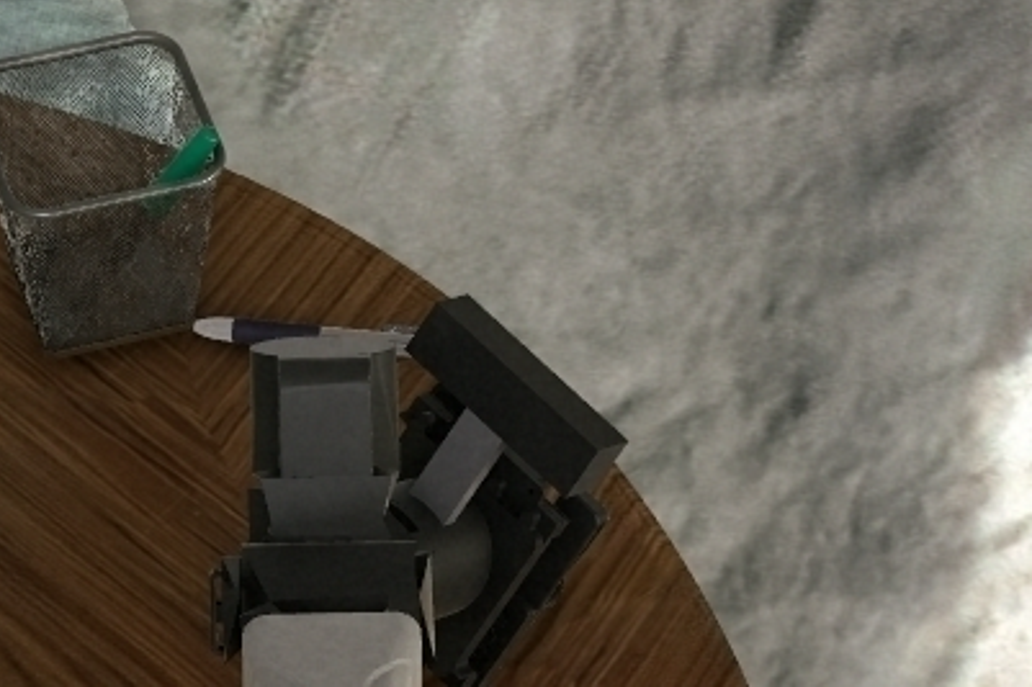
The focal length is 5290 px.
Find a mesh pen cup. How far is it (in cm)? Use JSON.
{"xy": [42, 279], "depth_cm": 236.4}
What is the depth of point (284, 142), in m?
3.108
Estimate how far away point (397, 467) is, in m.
2.052
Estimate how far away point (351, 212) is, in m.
3.069
